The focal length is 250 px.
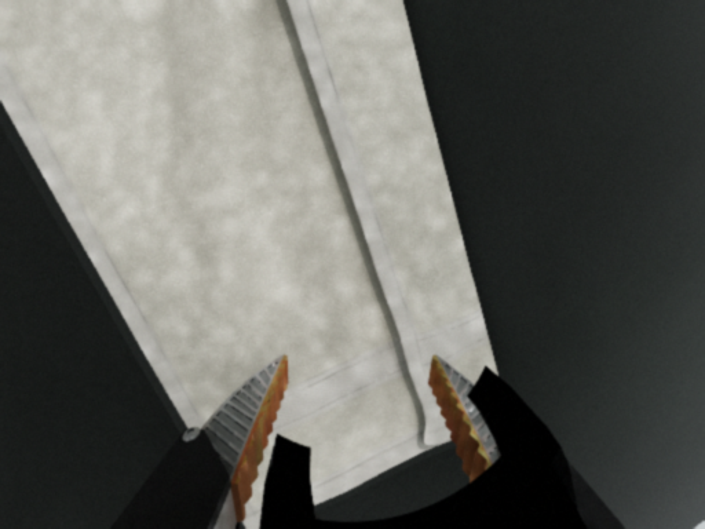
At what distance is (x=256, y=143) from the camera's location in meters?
0.137

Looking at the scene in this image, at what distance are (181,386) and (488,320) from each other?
0.207 m

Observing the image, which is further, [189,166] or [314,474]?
[314,474]

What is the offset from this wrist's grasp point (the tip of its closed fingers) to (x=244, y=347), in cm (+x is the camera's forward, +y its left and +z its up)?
(3.5, 6.8, 0.3)

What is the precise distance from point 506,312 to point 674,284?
6.39 inches

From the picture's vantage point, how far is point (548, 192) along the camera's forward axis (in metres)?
0.178

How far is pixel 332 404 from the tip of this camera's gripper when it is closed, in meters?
0.070

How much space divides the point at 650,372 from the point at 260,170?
1.174 ft

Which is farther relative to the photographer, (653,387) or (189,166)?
(653,387)

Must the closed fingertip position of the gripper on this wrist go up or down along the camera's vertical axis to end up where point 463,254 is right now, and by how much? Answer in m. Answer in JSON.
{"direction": "up", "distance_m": 0.059}

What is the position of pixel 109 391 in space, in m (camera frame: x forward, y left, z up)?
(0.144, 0.140, -0.074)

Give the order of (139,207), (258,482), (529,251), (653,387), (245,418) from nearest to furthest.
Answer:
(245,418), (139,207), (258,482), (529,251), (653,387)

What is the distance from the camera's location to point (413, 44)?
148 millimetres

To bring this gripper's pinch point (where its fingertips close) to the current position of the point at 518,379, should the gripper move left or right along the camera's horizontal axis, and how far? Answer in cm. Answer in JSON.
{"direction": "right", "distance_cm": 12.7}

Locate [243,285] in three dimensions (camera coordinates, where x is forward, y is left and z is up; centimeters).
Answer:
(14.3, 6.3, -1.2)

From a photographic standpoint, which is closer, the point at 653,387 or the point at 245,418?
the point at 245,418

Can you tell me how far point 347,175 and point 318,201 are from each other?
0.073 feet

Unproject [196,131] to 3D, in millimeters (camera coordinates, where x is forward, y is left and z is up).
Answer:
(128, 80, 68)

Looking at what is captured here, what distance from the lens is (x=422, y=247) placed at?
6.05 inches

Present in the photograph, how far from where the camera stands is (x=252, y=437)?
0.260 ft

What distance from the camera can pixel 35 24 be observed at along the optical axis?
114 millimetres

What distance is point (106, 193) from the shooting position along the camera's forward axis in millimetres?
126

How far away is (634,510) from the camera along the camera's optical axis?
0.243 m

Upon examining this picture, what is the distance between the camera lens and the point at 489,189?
170mm

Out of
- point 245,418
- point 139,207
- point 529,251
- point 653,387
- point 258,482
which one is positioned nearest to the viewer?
point 245,418

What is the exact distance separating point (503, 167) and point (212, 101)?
0.585 ft
